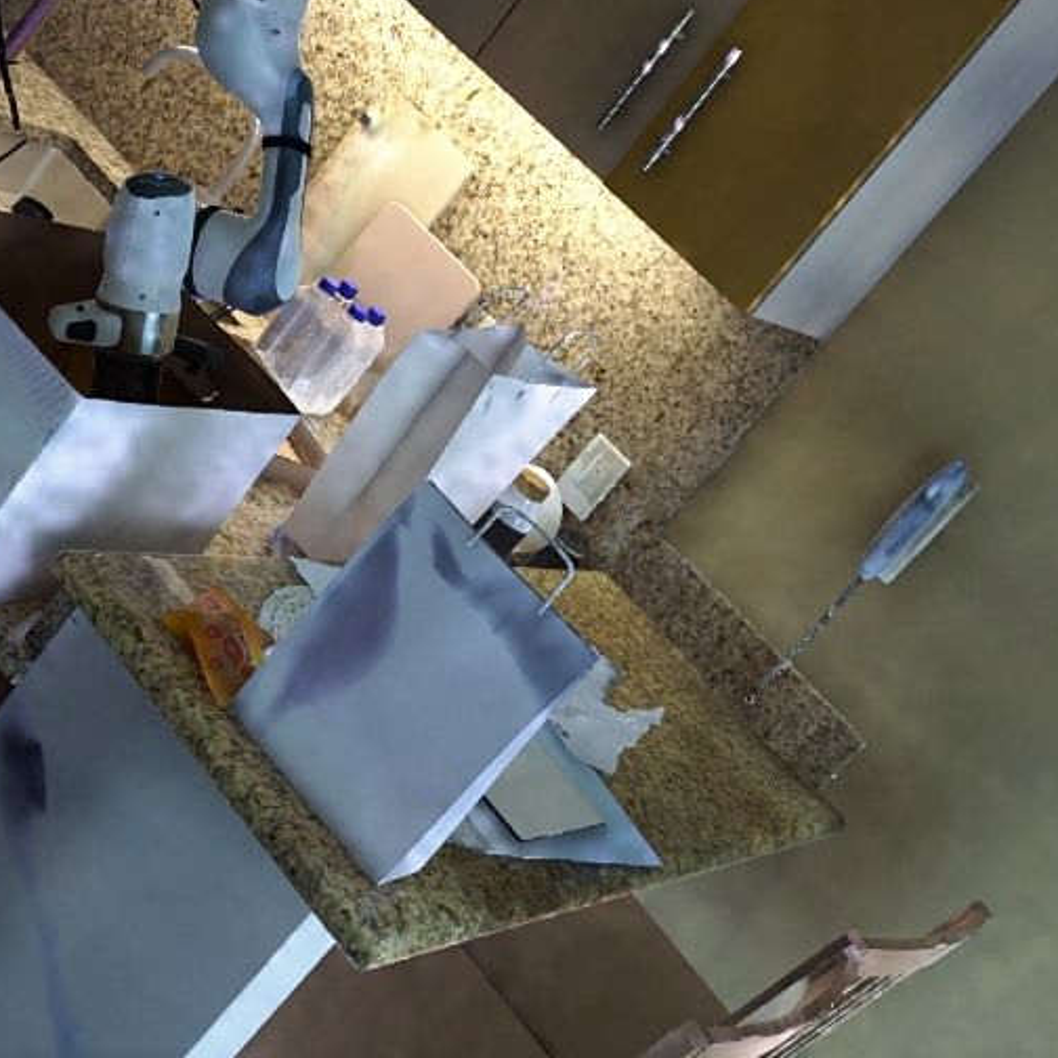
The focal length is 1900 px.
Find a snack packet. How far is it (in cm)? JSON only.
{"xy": [227, 632], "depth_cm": 180.3}
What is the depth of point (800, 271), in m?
2.425
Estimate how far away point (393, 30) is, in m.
3.050
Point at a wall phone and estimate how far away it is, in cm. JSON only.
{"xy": [891, 536], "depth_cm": 251.7}
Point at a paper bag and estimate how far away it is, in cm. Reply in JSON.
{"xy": [450, 414], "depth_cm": 226.3}
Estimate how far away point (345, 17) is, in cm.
309.9
